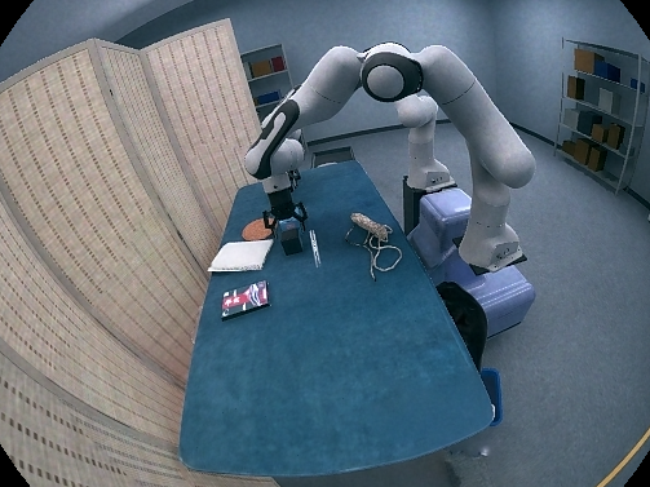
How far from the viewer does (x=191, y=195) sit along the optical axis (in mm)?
1307

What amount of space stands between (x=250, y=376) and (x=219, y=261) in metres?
0.486

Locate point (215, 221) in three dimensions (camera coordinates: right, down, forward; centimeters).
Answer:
(-67.0, -13.5, 150.9)

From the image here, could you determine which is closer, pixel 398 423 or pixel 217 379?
pixel 398 423

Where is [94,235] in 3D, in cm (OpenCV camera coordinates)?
(-77.6, -2.8, 65.1)

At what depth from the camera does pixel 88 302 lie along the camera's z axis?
2.085ft

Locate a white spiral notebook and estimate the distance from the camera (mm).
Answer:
[241, 253], 932 mm

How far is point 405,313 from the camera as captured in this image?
63.1 cm

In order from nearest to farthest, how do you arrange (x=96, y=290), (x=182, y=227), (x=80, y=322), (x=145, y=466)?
(x=145, y=466), (x=80, y=322), (x=96, y=290), (x=182, y=227)

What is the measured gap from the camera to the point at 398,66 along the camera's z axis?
37.8cm

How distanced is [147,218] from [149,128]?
426mm

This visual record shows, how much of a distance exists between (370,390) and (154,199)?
3.091ft

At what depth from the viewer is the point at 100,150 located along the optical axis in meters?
0.611

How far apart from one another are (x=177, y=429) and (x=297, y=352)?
1.902 feet

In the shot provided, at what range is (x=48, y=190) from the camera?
1.560 feet

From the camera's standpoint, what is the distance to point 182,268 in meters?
1.002

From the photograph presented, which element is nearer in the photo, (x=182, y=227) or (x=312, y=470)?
(x=312, y=470)

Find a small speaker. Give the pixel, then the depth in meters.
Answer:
(290, 243), 0.867 meters

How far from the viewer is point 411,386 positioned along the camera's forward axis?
48.0cm
